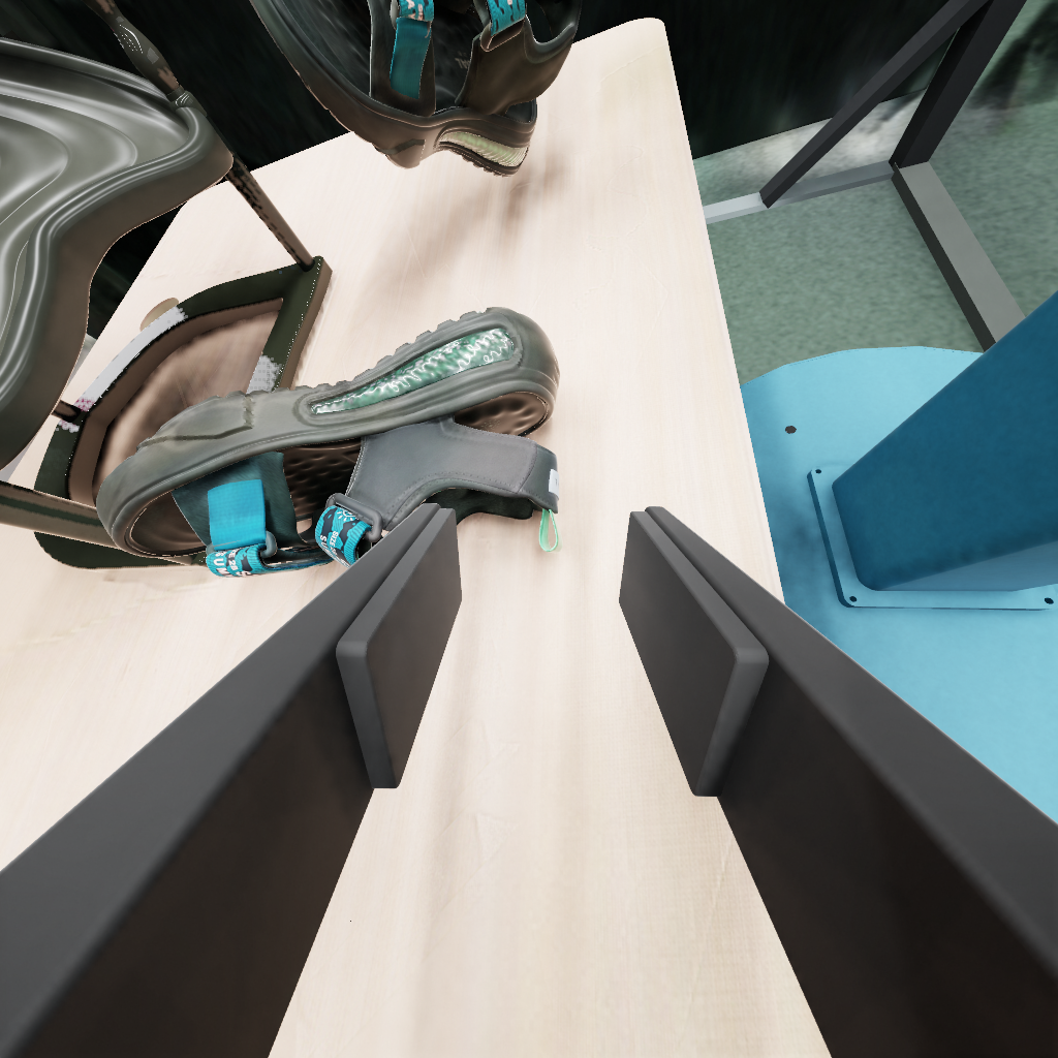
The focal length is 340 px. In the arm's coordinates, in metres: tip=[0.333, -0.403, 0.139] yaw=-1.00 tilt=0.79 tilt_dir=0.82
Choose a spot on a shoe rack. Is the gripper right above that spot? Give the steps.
Shoe rack: at (132, 151)
Going straight down, the gripper lands at: (581, 607)
Gap right in the picture: about -0.231 m
Gap up in the picture: about 0.243 m
Picture right, in the arm's axes = (cos(yaw), sin(yaw)) = (cos(-1.00), sin(-1.00)) = (0.540, -0.841)
Picture up, in the arm's axes = (-sin(yaw), cos(yaw)) = (0.841, 0.540)
Move = gap right * picture right + gap up * picture up = -0.231 * (0.540, -0.841) + 0.243 * (0.841, 0.540) = (0.080, 0.325) m
Target = tip + move = (0.333, -0.403) + (0.080, 0.325) = (0.413, -0.078) m
Distance to move = sqrt(0.080^2 + 0.325^2) = 0.335 m
Lined up (within 0.02 m)? 0.335 >= 0.02, so no
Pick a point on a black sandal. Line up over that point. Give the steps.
Black sandal: at (431, 438)
Going straight down, the gripper lands at: (581, 607)
Gap right in the picture: about -0.049 m
Gap up in the picture: about 0.057 m
Picture right, in the arm's axes = (cos(yaw), sin(yaw)) = (cos(-1.00), sin(-1.00)) = (0.540, -0.841)
Picture up, in the arm's axes = (-sin(yaw), cos(yaw)) = (0.841, 0.540)
Move = gap right * picture right + gap up * picture up = -0.049 * (0.540, -0.841) + 0.057 * (0.841, 0.540) = (0.021, 0.072) m
Target = tip + move = (0.333, -0.403) + (0.021, 0.072) = (0.354, -0.331) m
Distance to move = sqrt(0.021^2 + 0.072^2) = 0.075 m
Lined up already (within 0.02 m)? 0.075 >= 0.02, so no
